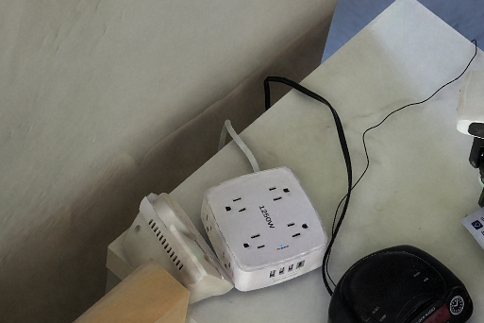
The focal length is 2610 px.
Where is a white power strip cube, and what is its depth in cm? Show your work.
Pixel: (253, 232)
Edge pixels: (243, 175), (285, 280)
Apparent span = sqrt((285 - 243)^2 + (280 - 175)^2) = 113 px
Physical span: about 11.3 cm
Depth = focal length * physical span / apparent span = 2610 * 11.3 / 113 = 261.0 cm
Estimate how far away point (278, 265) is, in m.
2.537
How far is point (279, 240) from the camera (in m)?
2.550
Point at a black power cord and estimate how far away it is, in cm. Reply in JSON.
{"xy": [267, 90], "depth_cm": 274.6}
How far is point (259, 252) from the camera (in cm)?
253.9
